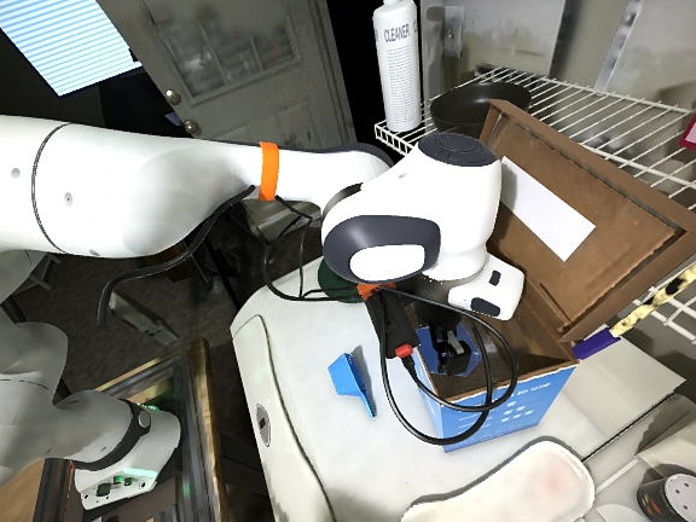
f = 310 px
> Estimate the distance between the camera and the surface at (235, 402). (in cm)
approx. 172.7 centimeters
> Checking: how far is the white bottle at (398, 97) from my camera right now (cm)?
approx. 60.9 centimeters
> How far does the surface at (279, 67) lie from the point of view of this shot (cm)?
approx. 172.1 centimeters
